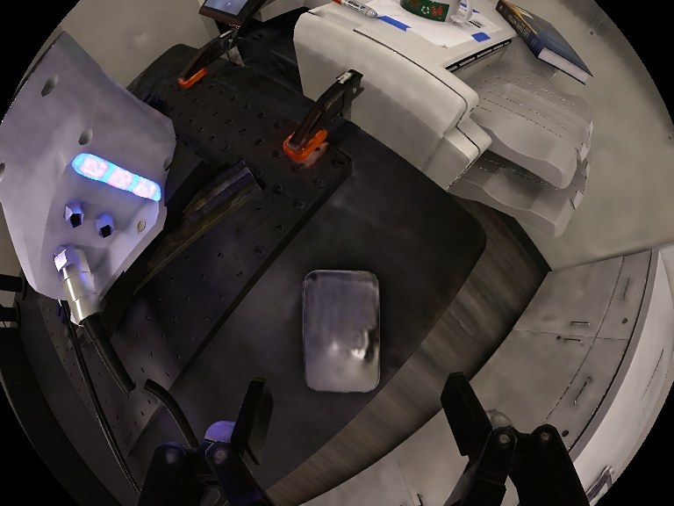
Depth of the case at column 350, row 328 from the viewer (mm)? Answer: 178 millimetres
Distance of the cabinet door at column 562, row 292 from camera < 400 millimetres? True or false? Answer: False
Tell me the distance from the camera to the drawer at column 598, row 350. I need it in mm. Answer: 464 millimetres
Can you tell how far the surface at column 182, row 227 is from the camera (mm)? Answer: 175 millimetres
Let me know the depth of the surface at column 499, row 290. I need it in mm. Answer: 1185 millimetres
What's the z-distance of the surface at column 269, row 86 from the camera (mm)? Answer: 244 millimetres
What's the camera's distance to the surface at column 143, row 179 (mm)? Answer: 132 millimetres
